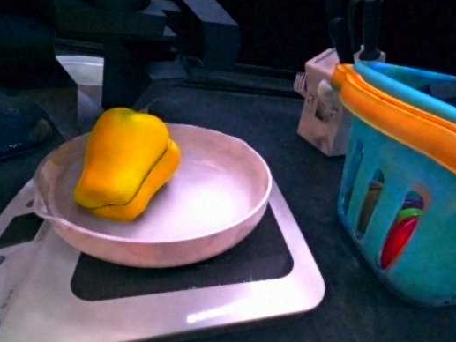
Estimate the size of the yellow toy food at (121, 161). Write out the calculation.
True size ≈ 5.2 cm
Opposite edges: (110, 204), (136, 112)
Apparent size = √((136 - 110)² + (204 - 112)²) = 96 px
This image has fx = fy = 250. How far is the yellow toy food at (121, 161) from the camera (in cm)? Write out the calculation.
Depth = focal length × true size / apparent size = 250 × 5.2 / 96 = 13.5 cm
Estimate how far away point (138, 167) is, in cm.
13.1
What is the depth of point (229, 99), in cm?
47.2
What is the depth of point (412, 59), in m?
0.485
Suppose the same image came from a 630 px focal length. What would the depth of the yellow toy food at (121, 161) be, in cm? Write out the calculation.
Depth = focal length × true size / apparent size = 630 × 5.2 / 96 = 34.1 cm
